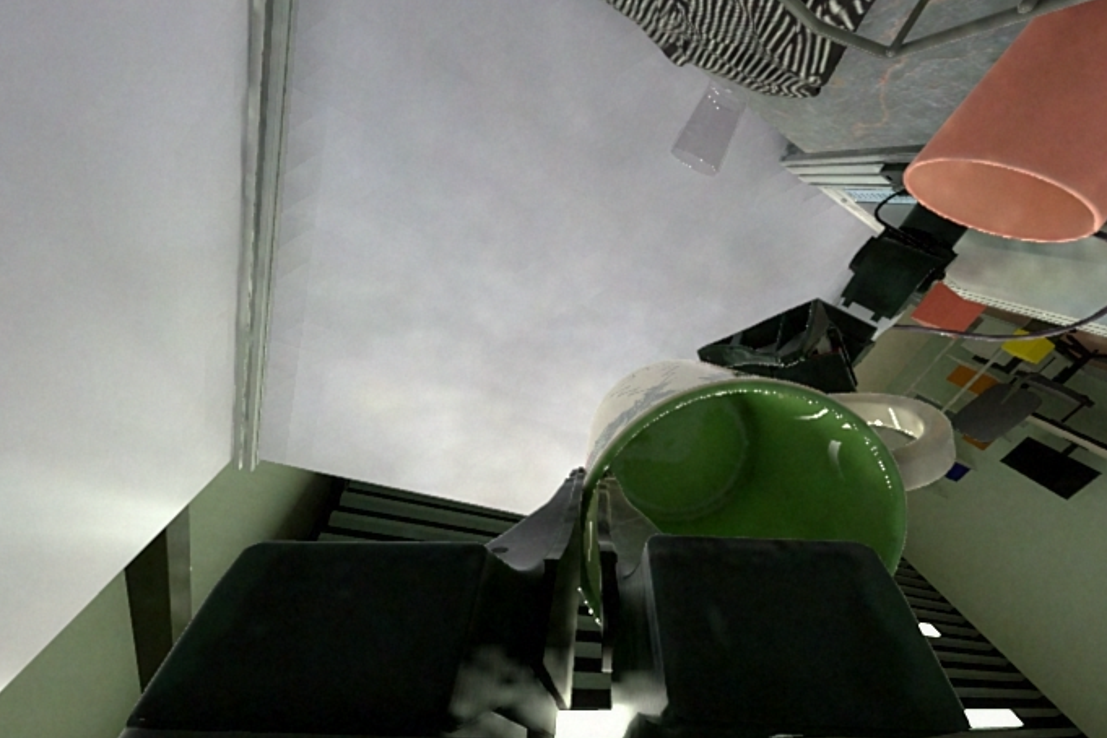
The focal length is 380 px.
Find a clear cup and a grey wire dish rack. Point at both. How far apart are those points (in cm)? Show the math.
Clear cup: pixel (720, 96), depth ≈ 50.7 cm
Grey wire dish rack: pixel (1028, 7), depth ≈ 13.6 cm
Difference in the image plane ≈ 28.1 cm
Depth difference = 50.7 − 13.6 = 37.1 cm
Straight-line distance = √(difference in the image plane² + depth difference²) = √(28.1² + 37.1²) = 46.5 cm
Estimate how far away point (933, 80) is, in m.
0.34
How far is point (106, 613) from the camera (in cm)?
79.3
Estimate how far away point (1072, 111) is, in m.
0.15
